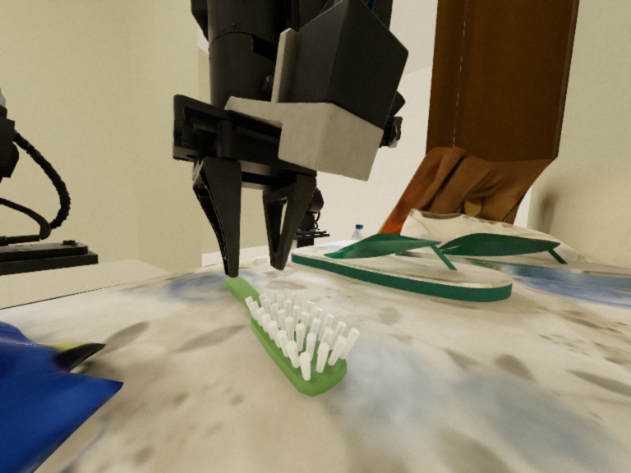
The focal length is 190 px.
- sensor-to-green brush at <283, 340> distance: 3.0 in.
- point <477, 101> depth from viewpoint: 20.8 in.
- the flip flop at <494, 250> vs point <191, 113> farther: The flip flop at <494, 250>.
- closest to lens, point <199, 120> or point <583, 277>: Point <199, 120>.
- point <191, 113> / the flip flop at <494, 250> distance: 14.3 in.
